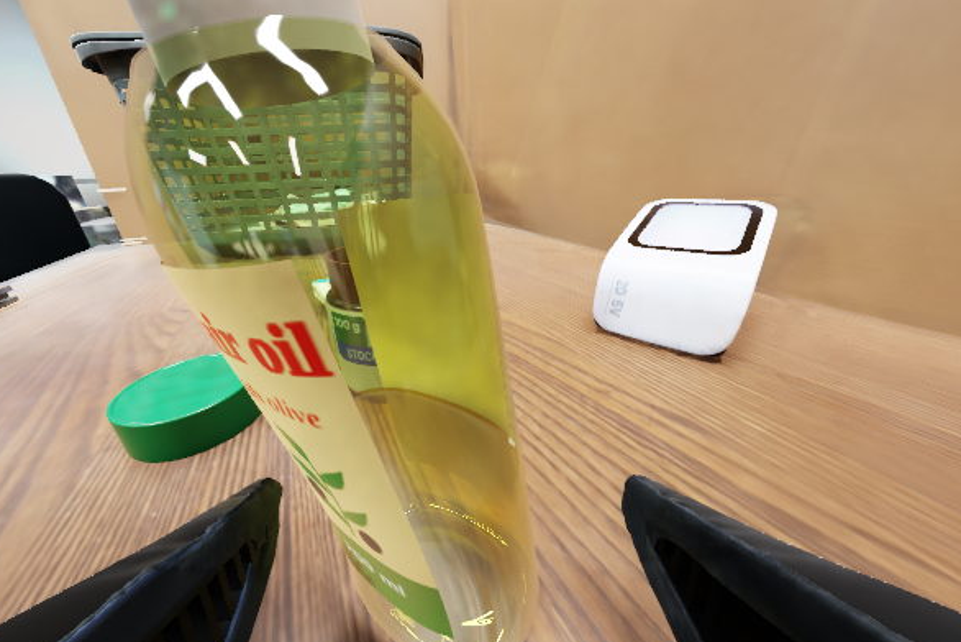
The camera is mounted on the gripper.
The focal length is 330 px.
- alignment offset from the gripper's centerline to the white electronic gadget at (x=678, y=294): right: 15.2 centimetres, up: 2.9 centimetres
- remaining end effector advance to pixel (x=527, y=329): 18.7 centimetres
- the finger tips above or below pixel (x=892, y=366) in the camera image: below
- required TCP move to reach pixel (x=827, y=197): right: 32.0 centimetres, up: 9.6 centimetres, forward: 21.7 centimetres
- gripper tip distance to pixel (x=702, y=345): 21.1 centimetres
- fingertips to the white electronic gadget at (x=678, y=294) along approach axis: 13.8 centimetres
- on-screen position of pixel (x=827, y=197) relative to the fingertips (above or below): above
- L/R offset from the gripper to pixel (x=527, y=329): right: 6.6 centimetres
